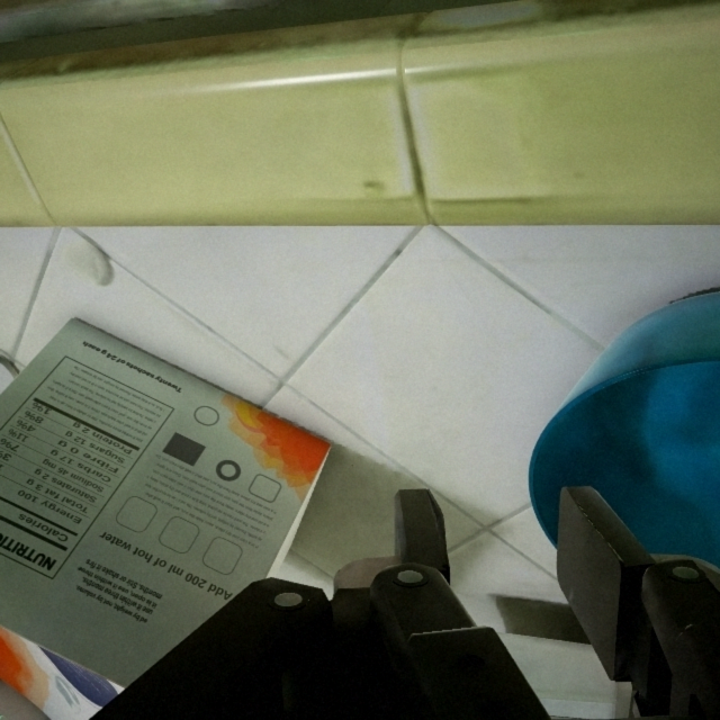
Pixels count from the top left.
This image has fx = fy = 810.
Operator: How far does the camera sit from the point at (639, 185)? Round it.
Robot: 22 cm
Operator: Along the optical axis, what's the offset from the point at (662, 117) to the point at (483, 378)? Round it.
Robot: 9 cm
Operator: Give me the range from the camera to the point at (138, 572). Round it.
Robot: 29 cm
Operator: Which is the more distant of the point at (420, 669) and the point at (437, 469)?
Robot: the point at (437, 469)
Operator: Given 60 cm, is the point at (147, 510) nearer the camera than that? Write 1 for yes and 0 for no.
Robot: 1
Operator: How far do you reckon the point at (639, 185) is from the point at (138, 572)? Round it.
Robot: 21 cm
